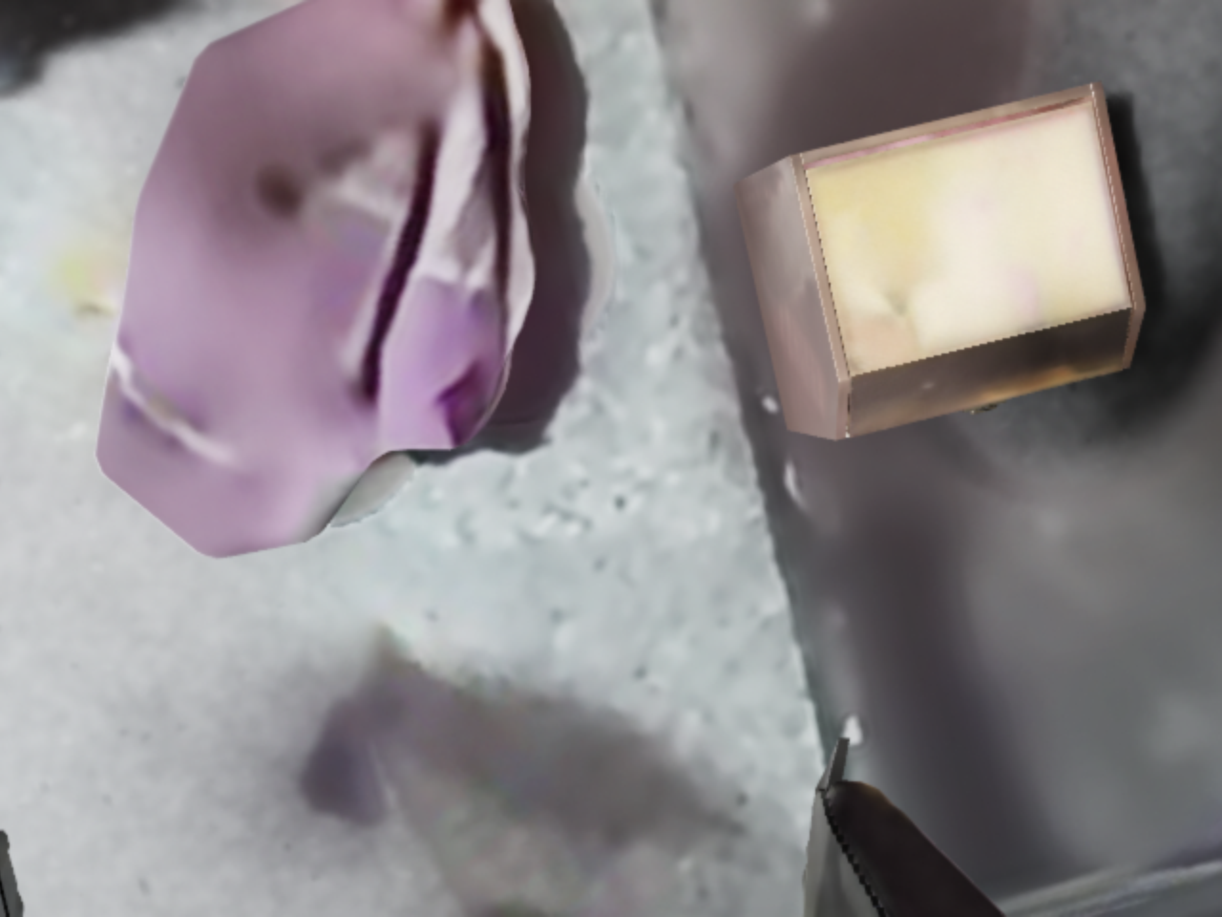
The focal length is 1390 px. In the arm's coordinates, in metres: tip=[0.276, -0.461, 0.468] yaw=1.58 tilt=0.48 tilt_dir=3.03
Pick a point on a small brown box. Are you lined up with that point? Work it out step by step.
Small brown box: pixel (1005, 239)
Spot straight below the gripper: (409, 440)
Gap right in the picture ≈ 0.206 m
Gap up in the picture ≈ 0.074 m
Picture right, in the arm's axes = (cos(yaw), sin(yaw)) = (cos(1.58), sin(1.58)) = (-0.009, 1.000)
Picture up, in the arm's axes = (-sin(yaw), cos(yaw)) = (-1.000, -0.009)
Move = gap right * picture right + gap up * picture up = 0.206 * (-0.009, 1.000) + 0.074 * (-1.000, -0.009) = (-0.076, 0.205) m
Goal = tip + move = (0.276, -0.461) + (-0.076, 0.205) = (0.200, -0.256) m
Distance to move = sqrt((-0.076)^2 + 0.205^2) = 0.219 m
Lined up (within 0.02 m)? 0.219 >= 0.02, so no
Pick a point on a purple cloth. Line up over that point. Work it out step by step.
Purple cloth: pixel (396, 224)
Spot straight below the gripper: (409, 440)
Gap right in the picture ≈ -0.004 m
Gap up in the picture ≈ 0.078 m
Picture right, in the arm's axes = (cos(yaw), sin(yaw)) = (cos(1.58), sin(1.58)) = (-0.009, 1.000)
Picture up, in the arm's axes = (-sin(yaw), cos(yaw)) = (-1.000, -0.009)
Move = gap right * picture right + gap up * picture up = -0.004 * (-0.009, 1.000) + 0.078 * (-1.000, -0.009) = (-0.078, -0.005) m
Goal = tip + move = (0.276, -0.461) + (-0.078, -0.005) = (0.198, -0.466) m
Distance to move = sqrt((-0.078)^2 + (-0.005)^2) = 0.078 m
Lined up already (within 0.02 m)? 0.078 >= 0.02, so no
